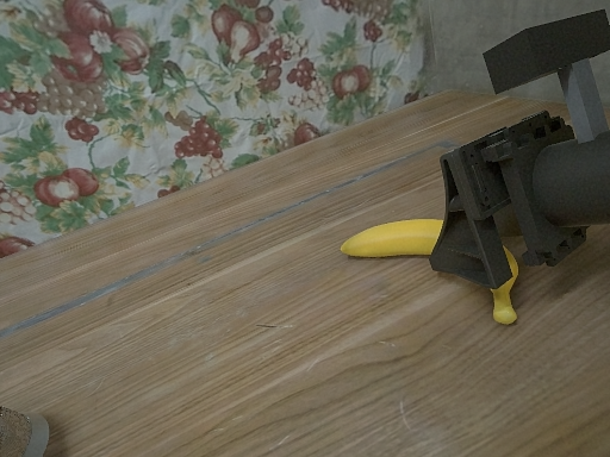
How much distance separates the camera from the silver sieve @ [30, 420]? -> 275 mm
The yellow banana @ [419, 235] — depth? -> 339 mm
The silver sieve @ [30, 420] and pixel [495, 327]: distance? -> 372 mm
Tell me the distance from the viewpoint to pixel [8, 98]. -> 541 mm
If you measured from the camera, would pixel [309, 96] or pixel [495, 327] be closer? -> pixel [495, 327]
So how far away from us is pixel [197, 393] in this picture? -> 287 mm
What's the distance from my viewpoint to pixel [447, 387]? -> 241 mm
